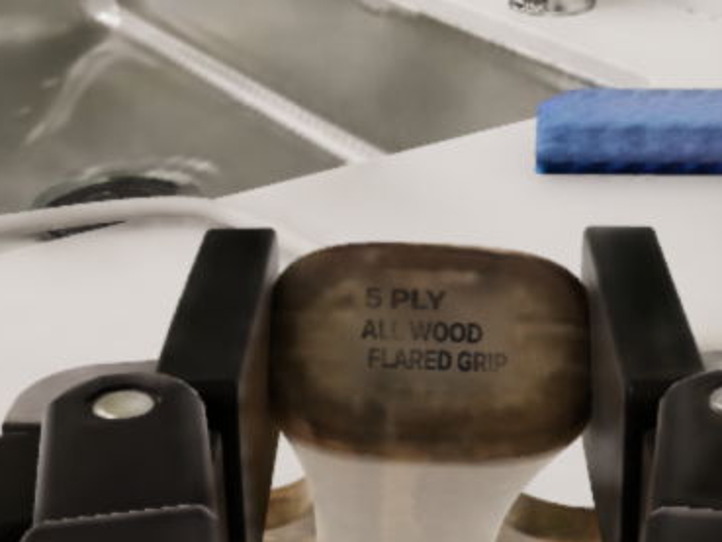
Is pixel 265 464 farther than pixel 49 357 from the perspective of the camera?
No

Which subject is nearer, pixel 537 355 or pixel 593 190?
pixel 537 355

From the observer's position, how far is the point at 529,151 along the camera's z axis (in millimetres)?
702

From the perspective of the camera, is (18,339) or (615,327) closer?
(615,327)

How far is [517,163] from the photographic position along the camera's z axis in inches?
27.16

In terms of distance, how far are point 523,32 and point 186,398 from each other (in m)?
0.78

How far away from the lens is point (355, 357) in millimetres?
149

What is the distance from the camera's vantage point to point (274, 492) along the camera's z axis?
0.23 meters

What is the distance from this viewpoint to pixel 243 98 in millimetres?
1197

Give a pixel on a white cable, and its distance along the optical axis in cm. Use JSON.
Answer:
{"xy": [304, 247], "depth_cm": 59.7}

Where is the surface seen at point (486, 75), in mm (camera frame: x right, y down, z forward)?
(74, -116, 927)

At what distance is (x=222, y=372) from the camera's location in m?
0.13

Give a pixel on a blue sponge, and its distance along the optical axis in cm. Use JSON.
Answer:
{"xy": [709, 139], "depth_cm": 66.1}

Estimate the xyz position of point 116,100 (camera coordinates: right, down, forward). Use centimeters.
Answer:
(-18.8, -13.1, 122.0)

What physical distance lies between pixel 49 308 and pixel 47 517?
1.588 feet

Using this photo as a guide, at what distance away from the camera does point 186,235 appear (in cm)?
63.2

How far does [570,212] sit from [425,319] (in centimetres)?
49.5

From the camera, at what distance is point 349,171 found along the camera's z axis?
68.9 cm

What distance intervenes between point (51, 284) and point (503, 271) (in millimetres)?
461
